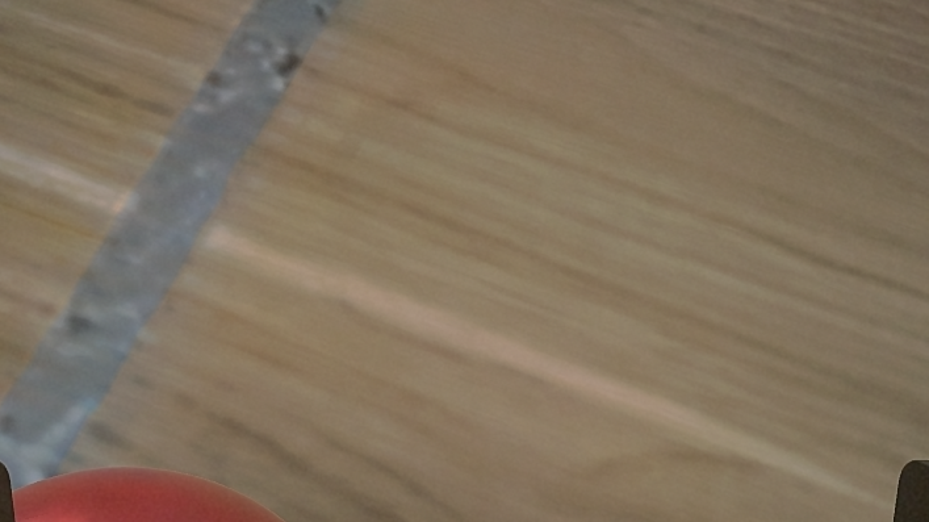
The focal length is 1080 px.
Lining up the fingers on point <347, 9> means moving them 1 inch to the left and 2 inches up.
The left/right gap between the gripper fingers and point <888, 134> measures 4 inches to the right.
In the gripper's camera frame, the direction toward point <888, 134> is up.
